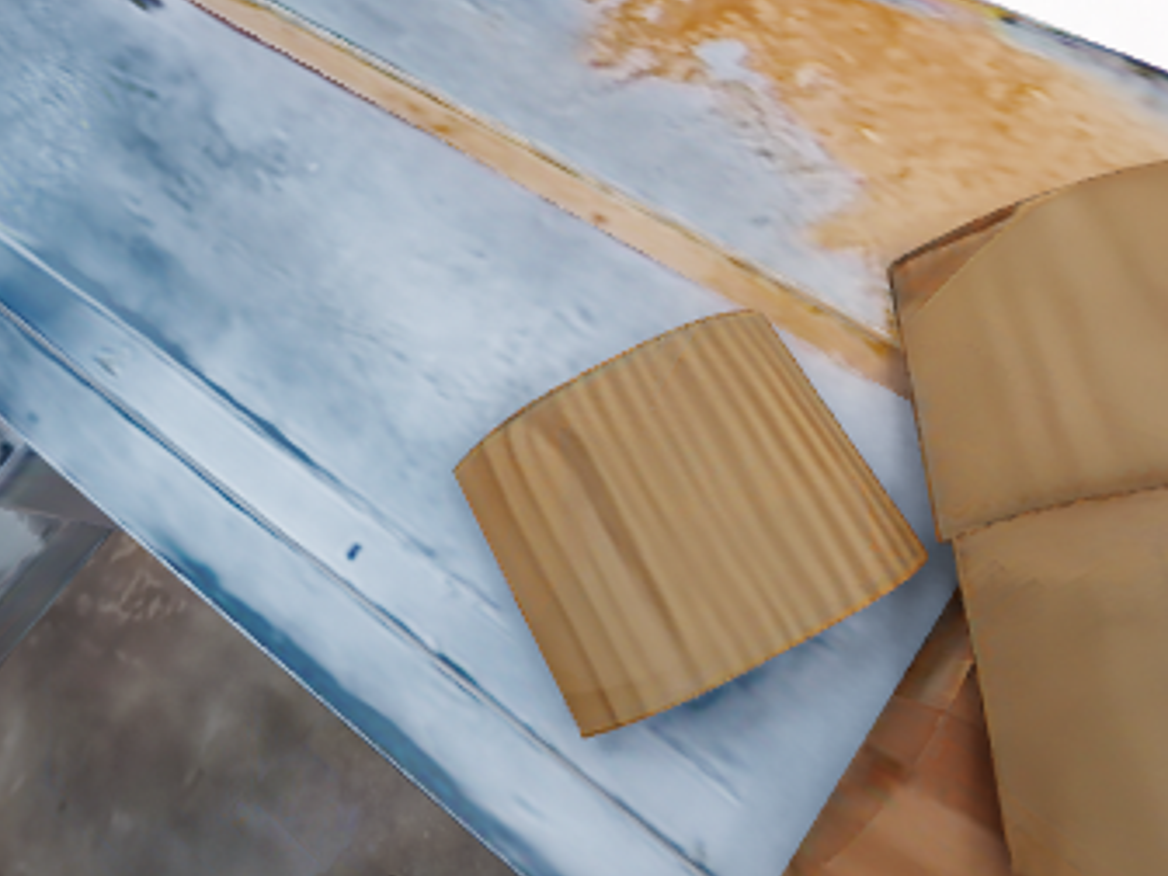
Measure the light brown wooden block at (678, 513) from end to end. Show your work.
True size ≈ 12.0 cm
Endpoints: (514, 596), (844, 431)
Size in the image = √((844 − 514)² + (596 − 431)²) = 369 px
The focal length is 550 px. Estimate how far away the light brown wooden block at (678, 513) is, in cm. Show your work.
Distance from the camera = focal length × true size ÷ size in the image = 550 × 12.0 ÷ 369 = 17.9 cm
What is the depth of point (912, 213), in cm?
20.6
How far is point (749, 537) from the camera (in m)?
0.159
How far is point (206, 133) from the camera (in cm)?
24.9
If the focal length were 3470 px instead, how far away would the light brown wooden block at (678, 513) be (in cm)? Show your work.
Distance from the camera = focal length × true size ÷ size in the image = 3470 × 12.0 ÷ 369 = 112.8 cm
